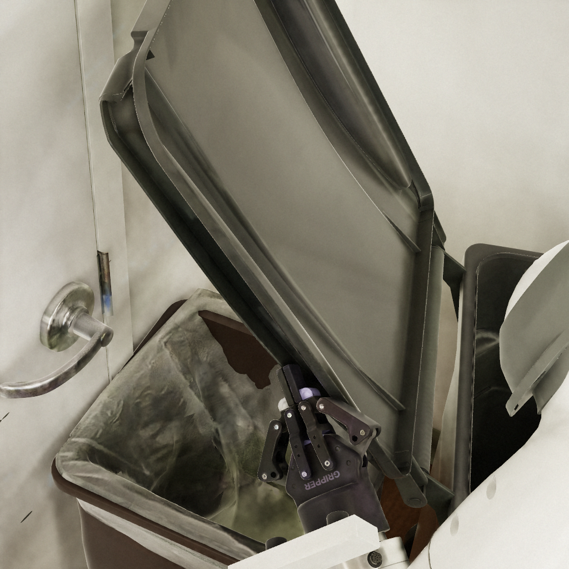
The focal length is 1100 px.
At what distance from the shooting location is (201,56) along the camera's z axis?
102.4 cm

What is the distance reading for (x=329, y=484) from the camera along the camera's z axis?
1.01 metres

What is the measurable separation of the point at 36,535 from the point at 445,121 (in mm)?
887

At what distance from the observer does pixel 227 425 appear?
171.2 centimetres

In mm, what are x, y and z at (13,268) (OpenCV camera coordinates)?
(-294, -17, 1198)

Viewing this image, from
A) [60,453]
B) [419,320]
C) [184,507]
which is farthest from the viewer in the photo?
[184,507]

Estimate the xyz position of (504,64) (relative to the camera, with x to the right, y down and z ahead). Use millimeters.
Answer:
(328, -328, 1643)

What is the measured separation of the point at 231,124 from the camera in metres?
1.05

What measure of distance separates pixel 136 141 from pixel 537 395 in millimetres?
432

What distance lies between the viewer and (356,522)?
0.90 m

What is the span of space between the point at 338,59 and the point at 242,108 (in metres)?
0.23

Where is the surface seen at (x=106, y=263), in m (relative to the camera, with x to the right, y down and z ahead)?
(-0.217, -0.026, 1.350)

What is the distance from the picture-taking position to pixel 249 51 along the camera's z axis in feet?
3.69

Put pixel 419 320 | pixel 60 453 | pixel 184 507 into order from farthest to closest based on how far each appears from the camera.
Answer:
pixel 184 507, pixel 60 453, pixel 419 320

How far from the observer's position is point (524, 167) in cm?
173.4

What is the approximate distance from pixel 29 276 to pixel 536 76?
0.82 m

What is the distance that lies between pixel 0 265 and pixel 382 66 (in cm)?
82.1

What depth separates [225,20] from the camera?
3.554 feet

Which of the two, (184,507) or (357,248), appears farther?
(184,507)

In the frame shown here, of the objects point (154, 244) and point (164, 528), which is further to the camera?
point (154, 244)

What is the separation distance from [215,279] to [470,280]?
21.51 inches

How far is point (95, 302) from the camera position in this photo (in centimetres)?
138.5

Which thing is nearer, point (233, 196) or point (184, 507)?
point (233, 196)
